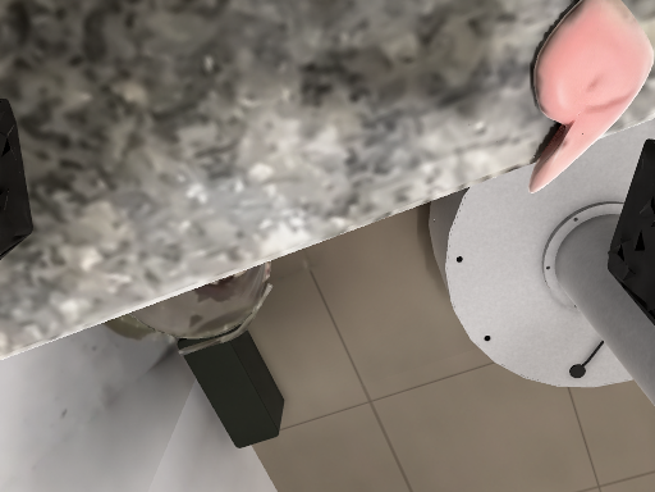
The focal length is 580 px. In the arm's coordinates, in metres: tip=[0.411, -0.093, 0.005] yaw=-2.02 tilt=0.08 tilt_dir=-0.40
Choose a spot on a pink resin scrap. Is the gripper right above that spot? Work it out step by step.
Pink resin scrap: at (599, 40)
Going straight down, the gripper lands at: (333, 118)
Error right in the picture: about 0.062 m
Error up in the picture: about 0.023 m
Picture right, in the arm's axes = (cos(yaw), sin(yaw)) = (cos(-2.02), sin(-2.02)) = (-0.434, -0.901)
Picture up, in the arm's axes = (-sin(yaw), cos(yaw)) = (0.901, -0.434)
Move = error right * picture right + error up * picture up = 0.062 * (-0.434, -0.901) + 0.023 * (0.901, -0.434) = (-0.006, -0.066) m
Goal = tip + move = (0.411, -0.093) + (-0.006, -0.066) = (0.405, -0.159) m
Distance to move = sqrt((-0.006)^2 + (-0.066)^2) = 0.066 m
Lined up (within 0.02 m)? 0.066 >= 0.02, so no
